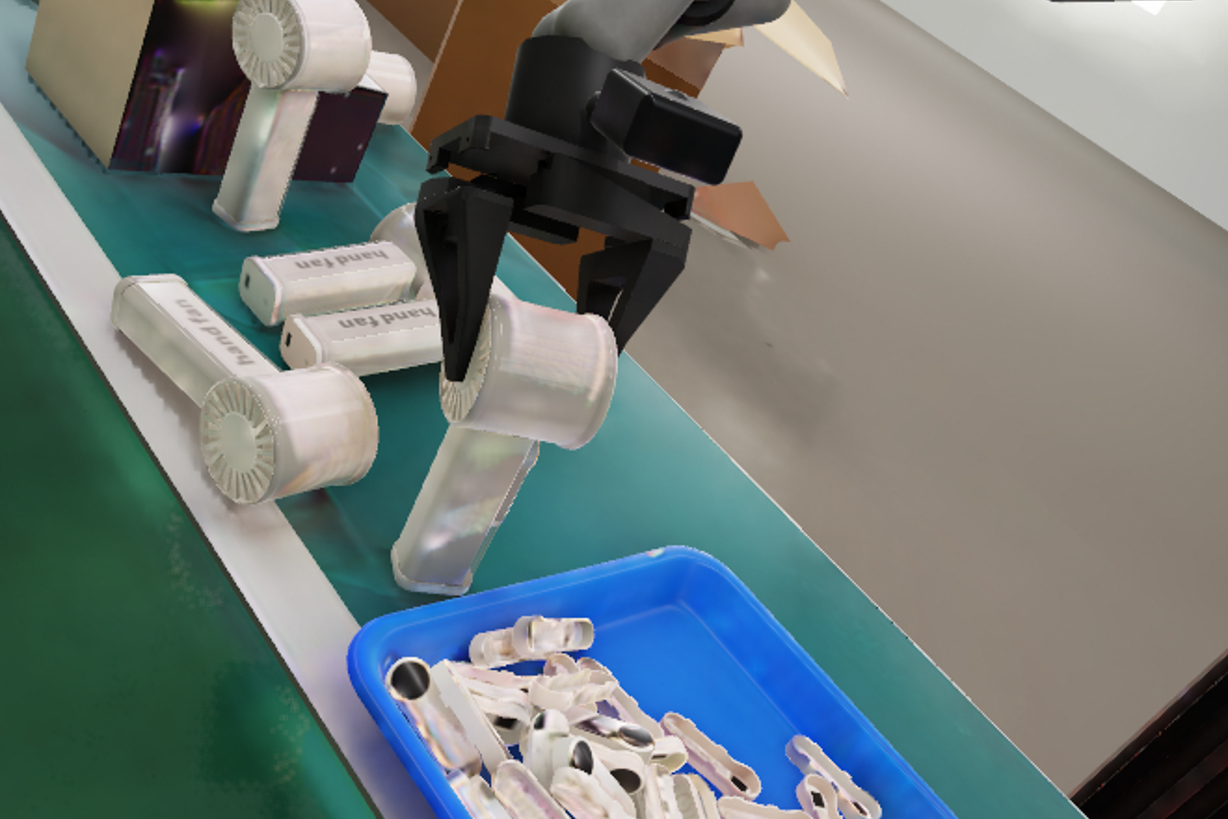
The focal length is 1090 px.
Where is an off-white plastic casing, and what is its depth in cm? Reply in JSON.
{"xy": [713, 756], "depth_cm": 51.2}
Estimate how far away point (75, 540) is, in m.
0.45
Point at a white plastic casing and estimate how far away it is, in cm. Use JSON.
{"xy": [464, 711], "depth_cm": 42.7}
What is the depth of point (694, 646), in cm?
57.6
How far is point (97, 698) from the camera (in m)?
0.40
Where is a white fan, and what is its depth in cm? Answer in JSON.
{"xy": [482, 445], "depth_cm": 46.7}
